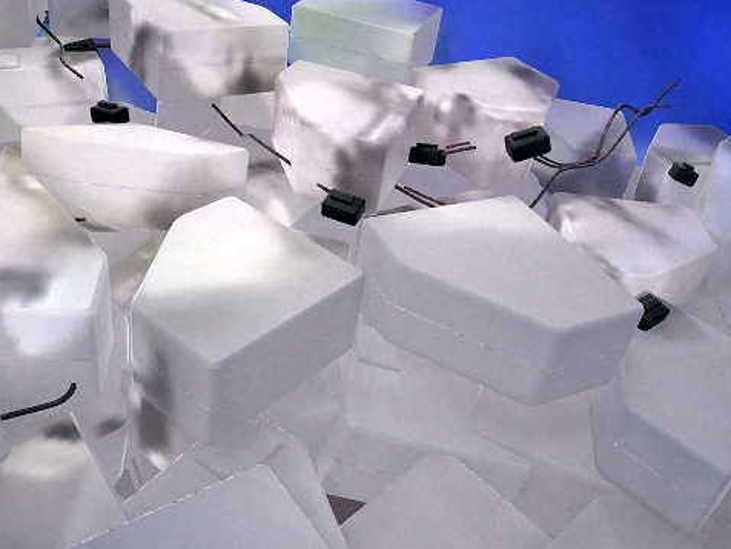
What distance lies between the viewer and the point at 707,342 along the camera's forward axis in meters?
0.203

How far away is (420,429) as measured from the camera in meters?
0.188

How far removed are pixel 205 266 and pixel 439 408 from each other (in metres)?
0.073

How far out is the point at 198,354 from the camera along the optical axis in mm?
148

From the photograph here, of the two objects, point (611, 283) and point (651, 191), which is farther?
point (651, 191)

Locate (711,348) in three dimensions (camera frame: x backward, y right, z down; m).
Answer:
(-0.201, 0.092, 0.020)

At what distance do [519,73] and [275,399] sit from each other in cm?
16.5

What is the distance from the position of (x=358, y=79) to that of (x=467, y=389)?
11.1 centimetres

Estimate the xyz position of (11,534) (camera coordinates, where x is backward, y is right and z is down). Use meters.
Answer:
(-0.149, -0.070, 0.052)

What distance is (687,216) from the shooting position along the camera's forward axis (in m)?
0.262

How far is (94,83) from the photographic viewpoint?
26.1cm

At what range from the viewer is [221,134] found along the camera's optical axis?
30.1cm

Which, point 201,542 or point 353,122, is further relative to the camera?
point 353,122

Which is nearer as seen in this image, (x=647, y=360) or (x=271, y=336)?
(x=271, y=336)

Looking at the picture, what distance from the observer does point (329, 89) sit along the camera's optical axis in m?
0.243

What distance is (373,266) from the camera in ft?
0.592

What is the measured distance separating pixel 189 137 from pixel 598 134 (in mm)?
166
